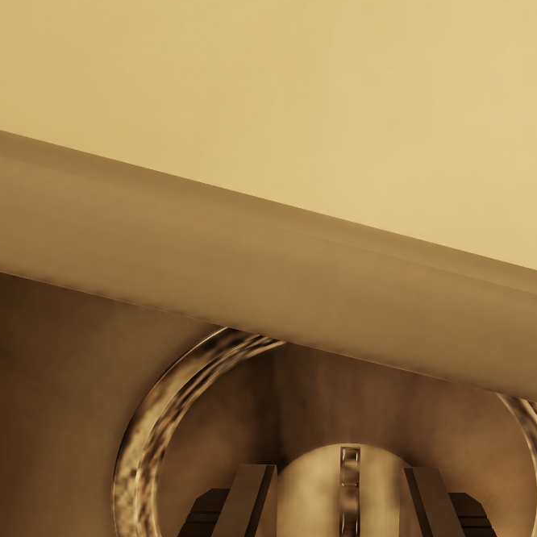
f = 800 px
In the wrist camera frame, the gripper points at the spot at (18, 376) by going up.
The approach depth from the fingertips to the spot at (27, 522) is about 2 cm.
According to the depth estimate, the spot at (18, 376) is 16 cm from the camera.
